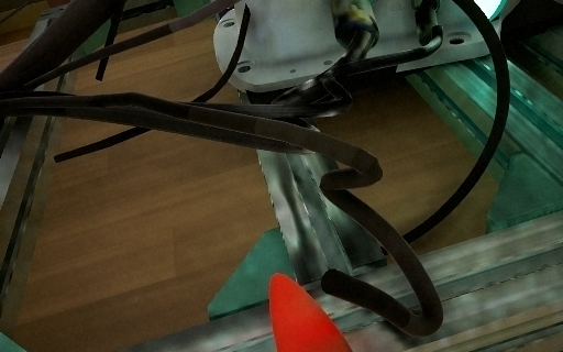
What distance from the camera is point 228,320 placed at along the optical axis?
0.635ft

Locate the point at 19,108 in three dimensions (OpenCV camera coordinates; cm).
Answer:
(-17.6, -4.5, 33.5)

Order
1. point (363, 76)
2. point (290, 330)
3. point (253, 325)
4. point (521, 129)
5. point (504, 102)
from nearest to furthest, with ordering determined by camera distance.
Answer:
point (290, 330) → point (253, 325) → point (504, 102) → point (521, 129) → point (363, 76)

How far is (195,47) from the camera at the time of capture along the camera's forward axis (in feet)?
1.600

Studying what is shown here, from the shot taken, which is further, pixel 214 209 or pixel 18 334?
pixel 214 209

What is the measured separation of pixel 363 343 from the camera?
174mm

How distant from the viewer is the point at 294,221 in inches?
8.82

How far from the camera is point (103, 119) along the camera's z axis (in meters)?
0.289

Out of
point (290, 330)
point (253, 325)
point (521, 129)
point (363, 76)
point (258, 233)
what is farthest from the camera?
point (363, 76)

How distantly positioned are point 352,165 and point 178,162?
0.714 ft

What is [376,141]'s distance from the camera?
31.9cm

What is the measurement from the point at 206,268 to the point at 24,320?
10.0cm

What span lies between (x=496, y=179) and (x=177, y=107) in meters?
0.173

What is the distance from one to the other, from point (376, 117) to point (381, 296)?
21.8 centimetres

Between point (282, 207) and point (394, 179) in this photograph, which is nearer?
point (282, 207)

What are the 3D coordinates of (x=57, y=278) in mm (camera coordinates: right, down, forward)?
(-127, 58, 284)

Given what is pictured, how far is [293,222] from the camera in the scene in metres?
0.224

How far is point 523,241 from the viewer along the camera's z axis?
0.193 meters

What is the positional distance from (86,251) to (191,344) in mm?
136

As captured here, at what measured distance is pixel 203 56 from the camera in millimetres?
468

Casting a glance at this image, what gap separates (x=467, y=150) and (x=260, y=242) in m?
0.147

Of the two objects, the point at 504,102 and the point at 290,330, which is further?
the point at 504,102

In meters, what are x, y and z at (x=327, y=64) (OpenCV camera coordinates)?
(0.029, -0.070, 0.312)
